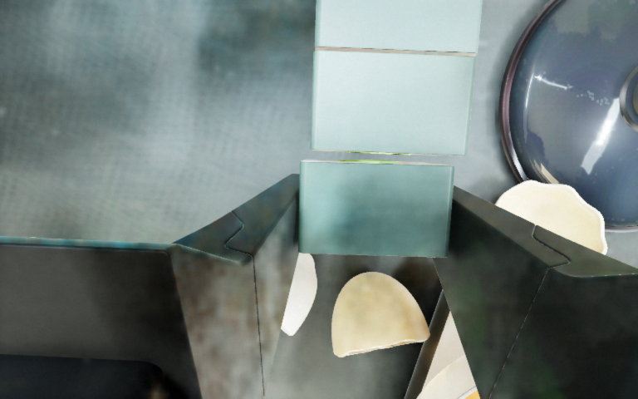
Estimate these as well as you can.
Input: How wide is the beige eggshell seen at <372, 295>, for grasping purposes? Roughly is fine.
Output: 4 cm.
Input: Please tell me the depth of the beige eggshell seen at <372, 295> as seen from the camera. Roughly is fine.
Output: 15 cm.
